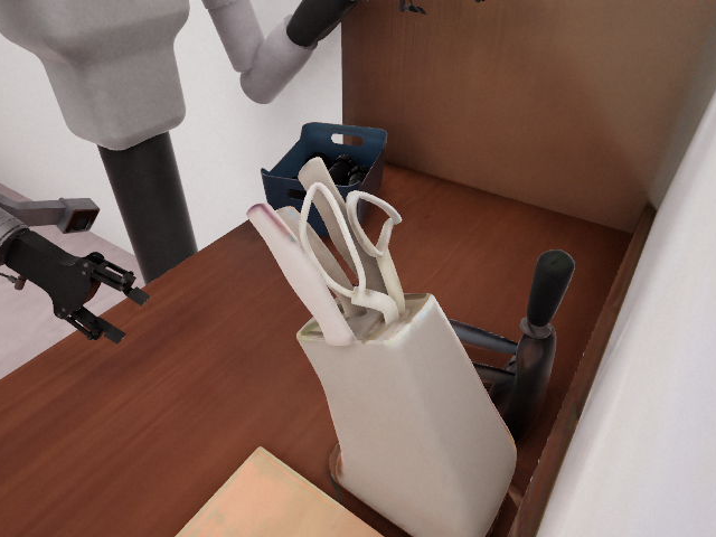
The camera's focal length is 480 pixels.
- point (404,473) vs point (10,427) nearer camera: point (404,473)
- 3D dist the white handled knife at pixel (331,324) to point (285,112): 35.0 inches
- distance camera to the white kitchen scissors at pixel (395,308): 14.6 inches
- depth order point (130,83) vs the white handled knife at pixel (331,324) - farther: point (130,83)
- point (285,112) depth estimate: 44.8 inches
- point (467,171) to the white kitchen scissors at pixel (395,308) dist: 25.7 inches
- farther from viewpoint point (708,291) vs point (467,171): point (467,171)
- camera range to point (170,9): 29.6 inches
